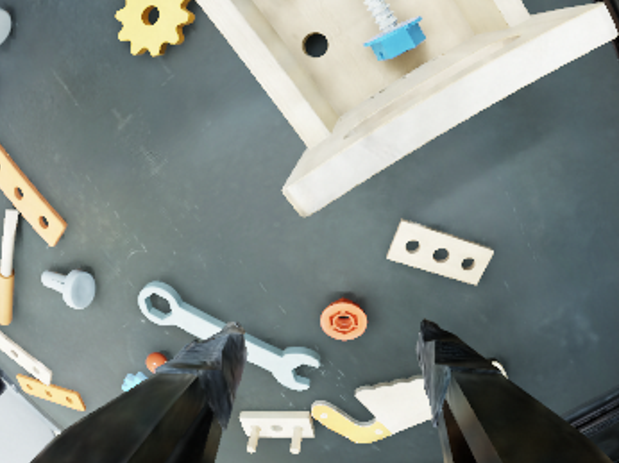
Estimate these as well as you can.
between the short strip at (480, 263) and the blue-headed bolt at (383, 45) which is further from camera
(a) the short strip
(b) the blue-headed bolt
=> a
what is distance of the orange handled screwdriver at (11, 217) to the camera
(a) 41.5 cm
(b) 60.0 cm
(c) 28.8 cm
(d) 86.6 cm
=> c
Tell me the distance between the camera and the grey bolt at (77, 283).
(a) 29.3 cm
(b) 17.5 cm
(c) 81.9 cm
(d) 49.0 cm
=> a
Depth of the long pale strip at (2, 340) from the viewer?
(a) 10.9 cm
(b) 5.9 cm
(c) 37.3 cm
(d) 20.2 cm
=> c
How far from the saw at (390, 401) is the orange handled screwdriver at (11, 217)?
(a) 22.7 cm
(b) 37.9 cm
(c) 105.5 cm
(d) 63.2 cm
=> b
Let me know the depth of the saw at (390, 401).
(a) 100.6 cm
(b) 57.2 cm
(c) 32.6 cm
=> c
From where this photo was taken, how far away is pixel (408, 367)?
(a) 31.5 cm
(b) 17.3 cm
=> a
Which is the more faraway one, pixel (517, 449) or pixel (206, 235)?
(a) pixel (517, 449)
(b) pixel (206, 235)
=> b
